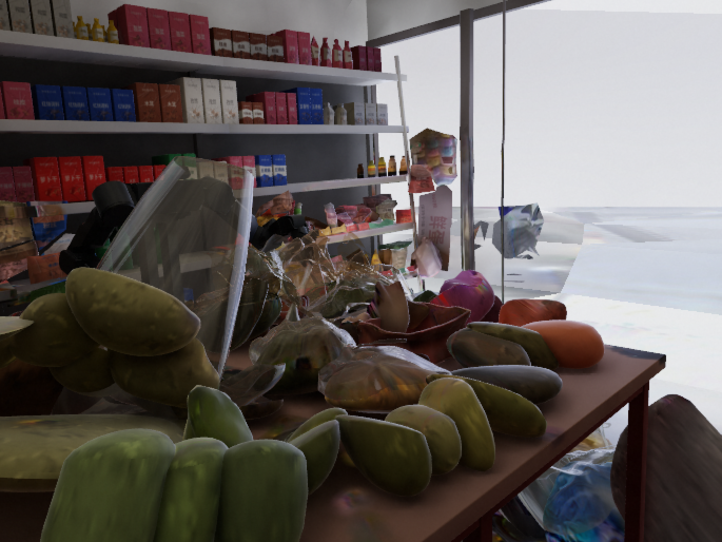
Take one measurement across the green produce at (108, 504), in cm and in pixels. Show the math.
True size ≈ 12.6 cm
Edges: (54, 491), (157, 516)
Size in pixels = √((157 - 54)² + (516 - 491)²) = 106 px
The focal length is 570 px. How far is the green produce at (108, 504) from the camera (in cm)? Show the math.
Distance from the camera = focal length · true size / size in pixels = 570 · 12.6 / 106 = 67.8 cm
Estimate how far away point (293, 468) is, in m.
0.786
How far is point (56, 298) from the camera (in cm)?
108.9
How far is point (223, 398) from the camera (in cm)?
106.9
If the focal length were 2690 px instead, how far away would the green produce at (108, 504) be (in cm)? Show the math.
Distance from the camera = focal length · true size / size in pixels = 2690 · 12.6 / 106 = 319.8 cm
